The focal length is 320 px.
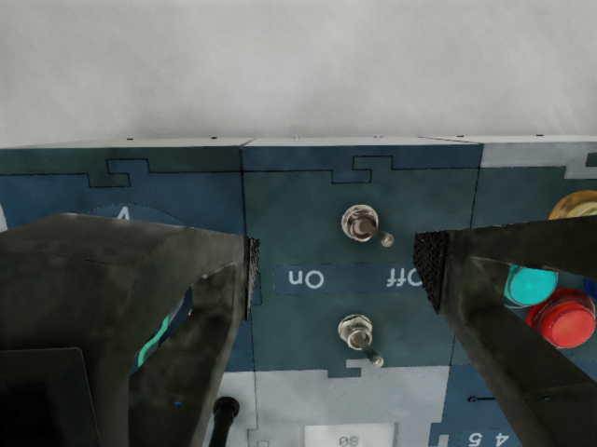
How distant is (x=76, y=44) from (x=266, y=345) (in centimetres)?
21.0

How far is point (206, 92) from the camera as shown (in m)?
0.20

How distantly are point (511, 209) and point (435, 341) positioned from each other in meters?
0.07

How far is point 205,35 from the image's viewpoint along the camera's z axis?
19.6 cm

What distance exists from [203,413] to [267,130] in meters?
0.18

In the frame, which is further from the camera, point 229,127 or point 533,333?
point 229,127

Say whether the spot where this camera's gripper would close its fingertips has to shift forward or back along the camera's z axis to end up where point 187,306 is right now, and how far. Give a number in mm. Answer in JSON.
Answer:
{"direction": "forward", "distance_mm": 35}

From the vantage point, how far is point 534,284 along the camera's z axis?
14.0cm

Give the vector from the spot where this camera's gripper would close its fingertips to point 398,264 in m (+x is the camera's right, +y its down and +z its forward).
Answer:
(0.033, 0.010, 0.033)

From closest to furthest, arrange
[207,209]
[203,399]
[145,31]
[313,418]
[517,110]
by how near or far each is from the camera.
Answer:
[203,399], [207,209], [313,418], [145,31], [517,110]

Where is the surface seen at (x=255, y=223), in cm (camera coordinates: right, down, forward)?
(-1.9, 0.0, 13.9)

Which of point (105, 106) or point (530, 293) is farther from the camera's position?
point (105, 106)

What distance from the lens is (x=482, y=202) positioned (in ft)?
0.46

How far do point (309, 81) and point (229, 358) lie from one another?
0.17m

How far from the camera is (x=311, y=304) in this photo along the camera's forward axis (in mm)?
151

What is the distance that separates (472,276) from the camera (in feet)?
0.27

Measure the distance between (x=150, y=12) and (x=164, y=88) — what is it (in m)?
0.04

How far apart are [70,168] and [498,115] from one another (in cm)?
24.7

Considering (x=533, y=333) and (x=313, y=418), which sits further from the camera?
(x=313, y=418)

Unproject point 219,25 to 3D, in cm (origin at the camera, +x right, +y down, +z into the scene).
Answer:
(-4.8, -12.0, 19.4)

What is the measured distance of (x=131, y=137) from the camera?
0.692 feet

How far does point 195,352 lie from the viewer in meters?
0.08

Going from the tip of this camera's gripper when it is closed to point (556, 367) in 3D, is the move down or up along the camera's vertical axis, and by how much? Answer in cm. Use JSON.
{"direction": "down", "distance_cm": 2.2}

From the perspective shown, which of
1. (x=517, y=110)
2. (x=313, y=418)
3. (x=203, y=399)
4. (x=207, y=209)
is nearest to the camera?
(x=203, y=399)

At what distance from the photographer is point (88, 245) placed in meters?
0.04

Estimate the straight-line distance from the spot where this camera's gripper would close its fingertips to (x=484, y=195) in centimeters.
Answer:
7.5

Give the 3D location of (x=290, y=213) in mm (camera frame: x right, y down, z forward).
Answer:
(-3, -4, 138)
